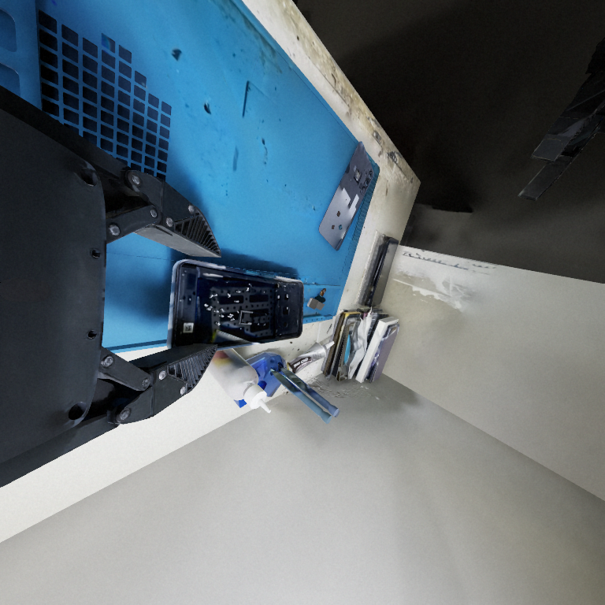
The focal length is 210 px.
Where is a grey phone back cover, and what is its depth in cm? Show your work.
Pixel: (355, 178)
Edge pixels: (327, 241), (367, 156)
Apparent size = sqrt((367 - 327)**2 + (241 - 156)**2) = 94 px
Physical size ~ 15.1 cm
Distance from the camera = focal length * physical size / apparent size = 210 * 15.1 / 94 = 33.7 cm
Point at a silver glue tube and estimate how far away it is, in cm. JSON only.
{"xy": [318, 352], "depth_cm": 40.2}
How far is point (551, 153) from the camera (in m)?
0.27
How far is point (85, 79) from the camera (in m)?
0.13
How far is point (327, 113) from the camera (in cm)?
25.8
